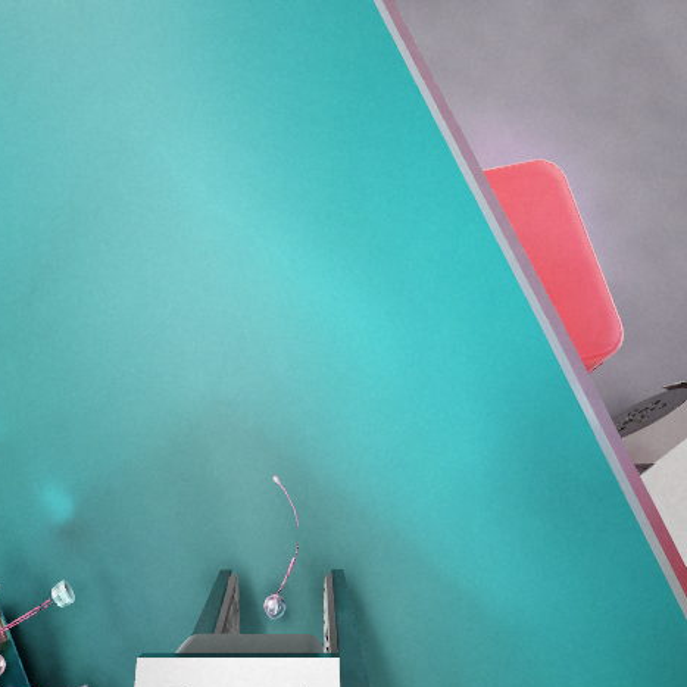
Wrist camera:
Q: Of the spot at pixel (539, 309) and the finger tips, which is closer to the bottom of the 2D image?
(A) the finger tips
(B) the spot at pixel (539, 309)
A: A
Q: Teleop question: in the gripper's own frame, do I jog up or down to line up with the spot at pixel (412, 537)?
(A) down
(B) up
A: B
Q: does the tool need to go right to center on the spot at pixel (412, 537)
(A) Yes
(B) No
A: A
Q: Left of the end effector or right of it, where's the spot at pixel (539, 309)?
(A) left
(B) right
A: B
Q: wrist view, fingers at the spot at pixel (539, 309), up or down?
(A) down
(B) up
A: B
